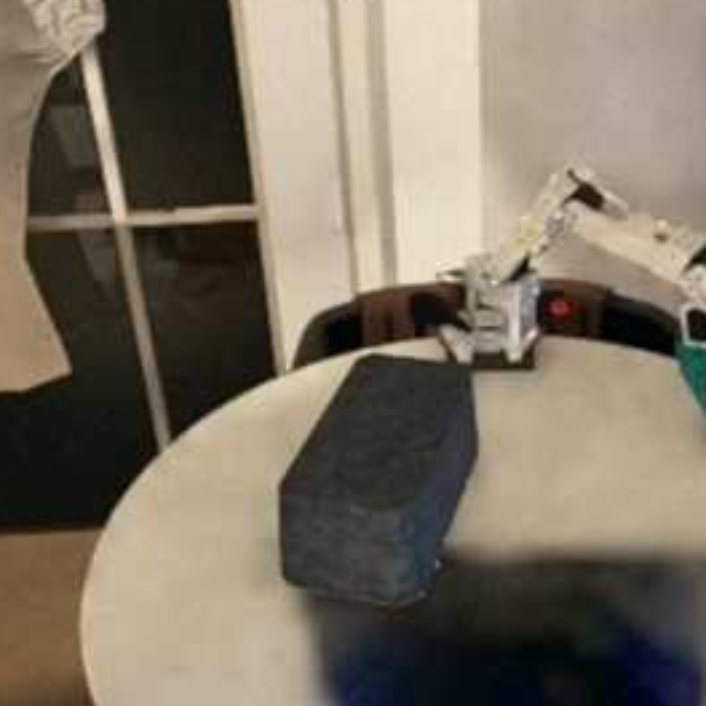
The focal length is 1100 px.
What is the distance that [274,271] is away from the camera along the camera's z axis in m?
1.896

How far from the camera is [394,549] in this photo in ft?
2.912

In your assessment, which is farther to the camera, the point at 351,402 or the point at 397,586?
the point at 351,402

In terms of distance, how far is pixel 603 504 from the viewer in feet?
3.306

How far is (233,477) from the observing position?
108.5 centimetres

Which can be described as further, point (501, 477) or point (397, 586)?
point (501, 477)

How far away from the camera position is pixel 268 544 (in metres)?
0.995

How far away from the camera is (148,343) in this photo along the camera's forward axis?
196.8cm

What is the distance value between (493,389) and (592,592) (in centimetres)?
32.4

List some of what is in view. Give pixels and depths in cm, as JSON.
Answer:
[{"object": "bin", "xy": [386, 522], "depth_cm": 87.7}]

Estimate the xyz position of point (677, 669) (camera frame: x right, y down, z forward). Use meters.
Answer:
(0.251, 0.245, 0.832)

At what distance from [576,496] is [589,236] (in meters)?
0.246

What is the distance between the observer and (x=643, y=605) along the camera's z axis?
2.929 ft

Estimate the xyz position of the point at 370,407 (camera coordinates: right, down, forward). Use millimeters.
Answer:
(17, 50, 1000)

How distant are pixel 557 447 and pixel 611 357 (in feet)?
0.615

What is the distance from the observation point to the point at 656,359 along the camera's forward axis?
3.986ft

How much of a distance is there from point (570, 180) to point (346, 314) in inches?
18.07
